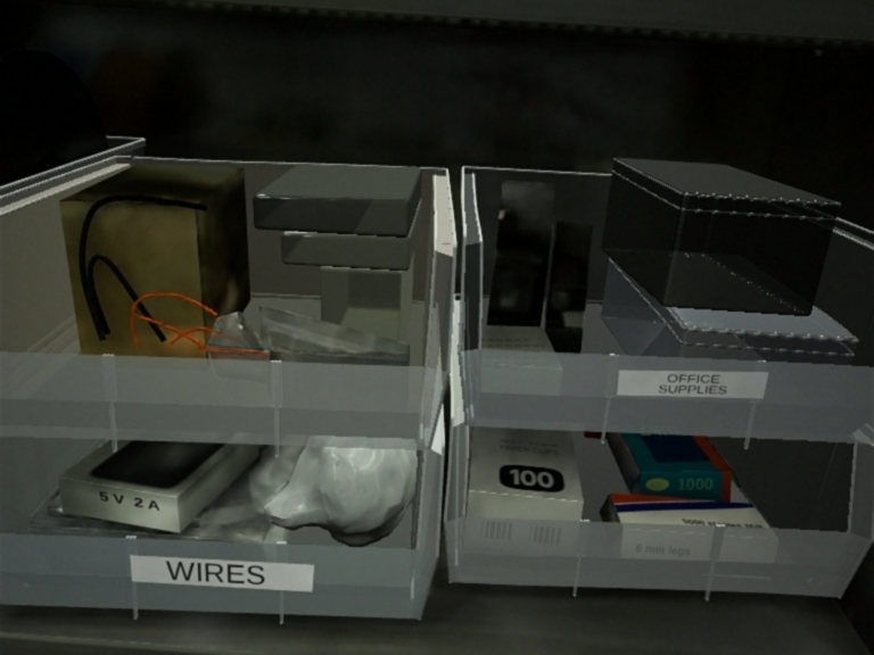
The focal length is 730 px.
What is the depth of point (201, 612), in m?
0.468
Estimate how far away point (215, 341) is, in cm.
42.5
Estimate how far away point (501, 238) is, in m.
0.559
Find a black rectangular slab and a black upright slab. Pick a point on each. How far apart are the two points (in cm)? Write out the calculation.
Black rectangular slab: pixel (533, 238), depth ~ 55.5 cm
Black upright slab: pixel (562, 289), depth ~ 56.4 cm
Gap in the image plane ~ 4.5 cm
Depth gap = 56.4 - 55.5 = 0.9 cm
Total distance = sqrt(gap in the image plane**2 + depth gap**2) = sqrt(4.5**2 + 0.9**2) = 4.6 cm
